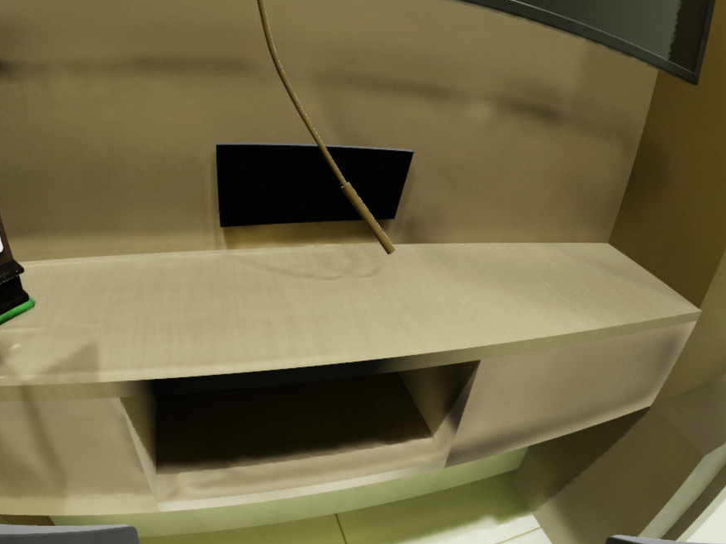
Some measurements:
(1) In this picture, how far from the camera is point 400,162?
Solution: ~554 millimetres
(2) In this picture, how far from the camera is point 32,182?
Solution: ~437 millimetres
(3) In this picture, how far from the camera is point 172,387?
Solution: ~355 millimetres
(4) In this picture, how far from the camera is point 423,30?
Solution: ~493 millimetres
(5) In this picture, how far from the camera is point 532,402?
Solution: ~521 millimetres
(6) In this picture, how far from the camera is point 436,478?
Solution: ~1015 millimetres
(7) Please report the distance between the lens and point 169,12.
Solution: ~405 millimetres
